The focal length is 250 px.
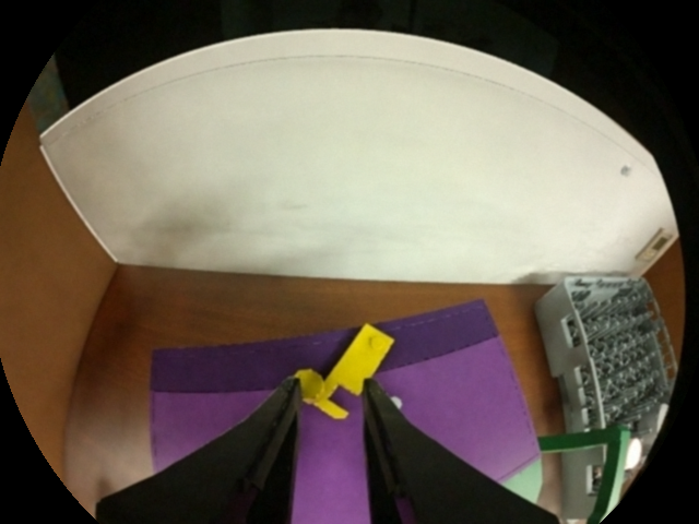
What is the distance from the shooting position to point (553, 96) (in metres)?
0.166

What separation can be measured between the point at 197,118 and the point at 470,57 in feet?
0.956

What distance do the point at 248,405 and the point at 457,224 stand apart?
33.6cm

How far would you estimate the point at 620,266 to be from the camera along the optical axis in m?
0.398

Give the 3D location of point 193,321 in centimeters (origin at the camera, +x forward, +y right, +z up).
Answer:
(38.6, -28.4, -10.9)

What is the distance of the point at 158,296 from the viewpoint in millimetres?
409

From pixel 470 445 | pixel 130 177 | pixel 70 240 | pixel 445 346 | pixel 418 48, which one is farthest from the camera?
pixel 70 240

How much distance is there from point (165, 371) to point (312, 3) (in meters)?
0.342

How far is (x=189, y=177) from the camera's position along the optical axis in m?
0.277

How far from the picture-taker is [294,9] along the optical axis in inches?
6.26

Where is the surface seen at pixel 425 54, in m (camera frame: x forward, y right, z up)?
(0.165, 0.069, 0.190)

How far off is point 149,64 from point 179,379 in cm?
37.1

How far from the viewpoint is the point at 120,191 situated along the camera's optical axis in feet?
0.921

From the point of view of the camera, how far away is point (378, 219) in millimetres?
339

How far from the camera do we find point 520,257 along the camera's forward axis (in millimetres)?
389

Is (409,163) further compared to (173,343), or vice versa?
(173,343)

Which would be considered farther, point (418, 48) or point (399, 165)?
point (399, 165)

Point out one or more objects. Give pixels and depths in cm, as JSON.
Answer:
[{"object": "gray dishwasher rack", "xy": [572, 395], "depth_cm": 26.5}]
